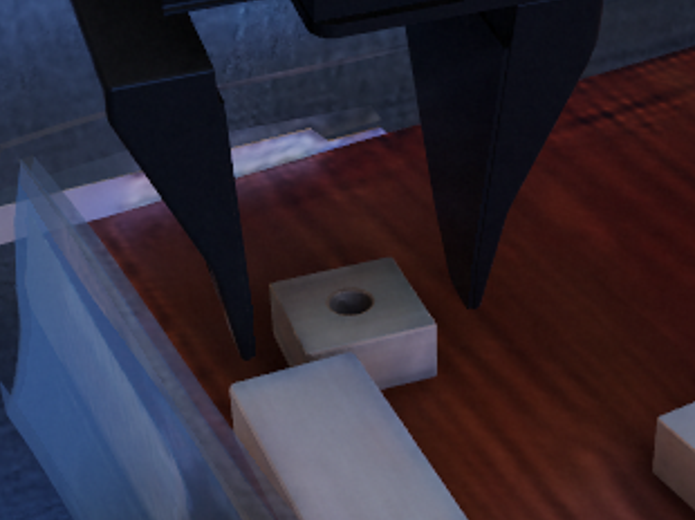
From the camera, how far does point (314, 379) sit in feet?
1.06

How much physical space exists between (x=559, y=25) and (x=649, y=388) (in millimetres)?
87

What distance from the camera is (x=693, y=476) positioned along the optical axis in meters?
0.30

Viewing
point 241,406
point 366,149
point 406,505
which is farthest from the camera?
point 366,149

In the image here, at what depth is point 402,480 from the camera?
0.973ft

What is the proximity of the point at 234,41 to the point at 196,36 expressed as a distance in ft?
0.96

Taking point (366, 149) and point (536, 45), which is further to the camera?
point (366, 149)

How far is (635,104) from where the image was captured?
0.45 meters

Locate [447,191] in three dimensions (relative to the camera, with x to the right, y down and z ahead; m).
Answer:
(0.022, -0.015, 0.346)

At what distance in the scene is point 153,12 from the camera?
0.30 metres

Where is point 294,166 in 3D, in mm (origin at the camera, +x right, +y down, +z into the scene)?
(-15, -26, 429)

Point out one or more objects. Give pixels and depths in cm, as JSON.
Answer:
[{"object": "small block", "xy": [388, 328], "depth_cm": 33.9}]

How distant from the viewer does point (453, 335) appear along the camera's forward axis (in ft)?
1.18

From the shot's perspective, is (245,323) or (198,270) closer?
(245,323)

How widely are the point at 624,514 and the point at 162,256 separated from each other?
144 millimetres

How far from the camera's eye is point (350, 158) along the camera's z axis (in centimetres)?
43.2

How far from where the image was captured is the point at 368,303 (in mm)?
351

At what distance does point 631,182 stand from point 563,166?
0.02 m
